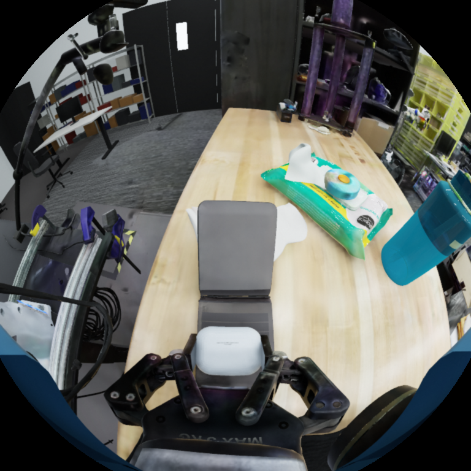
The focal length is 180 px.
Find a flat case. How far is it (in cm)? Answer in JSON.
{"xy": [226, 271], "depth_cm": 21.9}
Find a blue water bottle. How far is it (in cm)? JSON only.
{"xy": [409, 259], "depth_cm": 18.6}
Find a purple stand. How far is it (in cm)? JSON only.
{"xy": [363, 79], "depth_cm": 35.4}
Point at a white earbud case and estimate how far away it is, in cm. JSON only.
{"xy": [221, 357], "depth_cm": 13.2}
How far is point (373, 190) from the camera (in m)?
0.369
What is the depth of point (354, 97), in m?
0.430
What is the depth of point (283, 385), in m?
0.161
